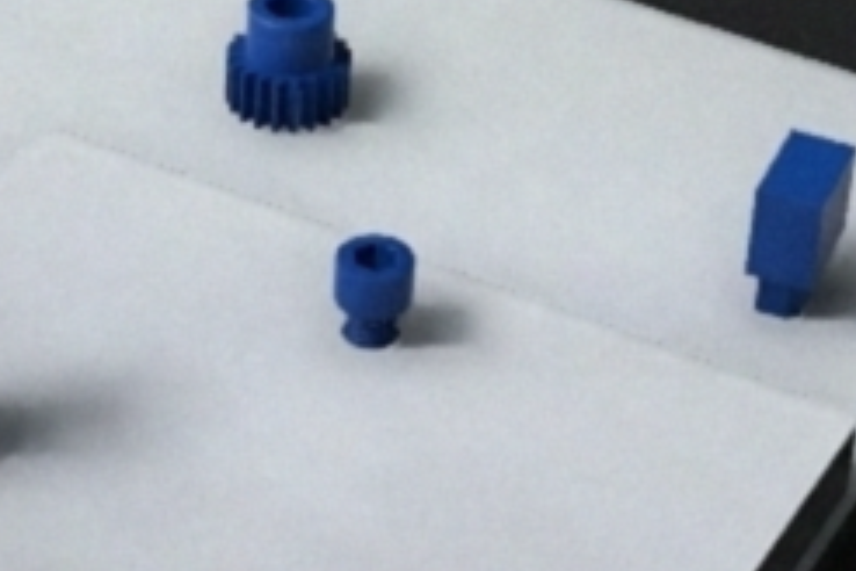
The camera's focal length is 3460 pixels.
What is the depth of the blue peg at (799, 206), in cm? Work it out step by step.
Real size: about 3.1 cm
Edge pixels: (778, 316), (814, 136)
Size in pixels = sqrt((814 - 778)^2 + (316 - 136)^2) = 184 px
Distance = focal length * real size / size in pixels = 3460 * 3.1 / 184 = 58.3 cm
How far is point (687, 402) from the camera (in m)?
0.540
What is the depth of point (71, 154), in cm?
58.3
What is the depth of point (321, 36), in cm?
61.4
